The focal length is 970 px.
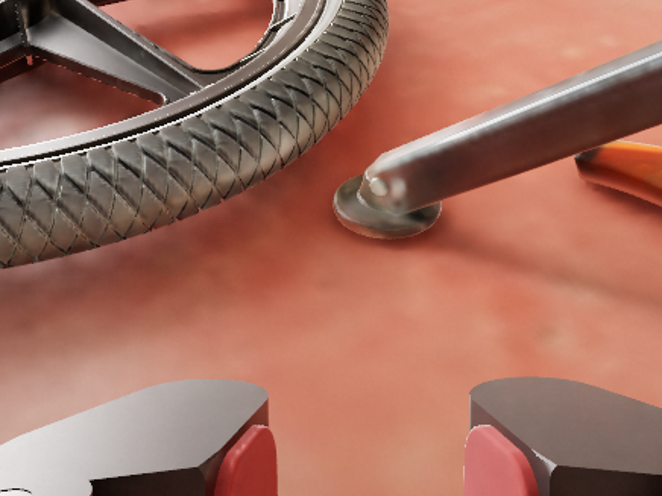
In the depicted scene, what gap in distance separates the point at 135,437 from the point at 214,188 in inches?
11.90

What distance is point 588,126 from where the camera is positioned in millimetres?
391

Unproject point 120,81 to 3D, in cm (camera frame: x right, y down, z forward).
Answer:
(-11.4, -9.0, 52.7)

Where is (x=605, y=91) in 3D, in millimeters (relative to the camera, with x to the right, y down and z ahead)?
(108, -62, 380)

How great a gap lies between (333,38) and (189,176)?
0.435 feet

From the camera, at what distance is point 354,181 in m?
0.493

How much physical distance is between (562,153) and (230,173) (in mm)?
152

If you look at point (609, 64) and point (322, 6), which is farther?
point (322, 6)

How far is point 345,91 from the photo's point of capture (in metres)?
0.507

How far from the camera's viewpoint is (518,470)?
14.7 centimetres

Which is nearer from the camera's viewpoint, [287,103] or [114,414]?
[114,414]

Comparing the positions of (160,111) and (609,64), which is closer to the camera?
(609,64)

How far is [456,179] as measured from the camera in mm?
438

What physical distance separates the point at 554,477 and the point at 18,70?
517 millimetres

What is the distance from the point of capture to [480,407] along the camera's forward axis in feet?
0.554

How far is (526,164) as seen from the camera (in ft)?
1.364

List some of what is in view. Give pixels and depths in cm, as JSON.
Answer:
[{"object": "bike repair stand", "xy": [397, 199], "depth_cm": 46.2}]

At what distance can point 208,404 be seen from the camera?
17.3 cm
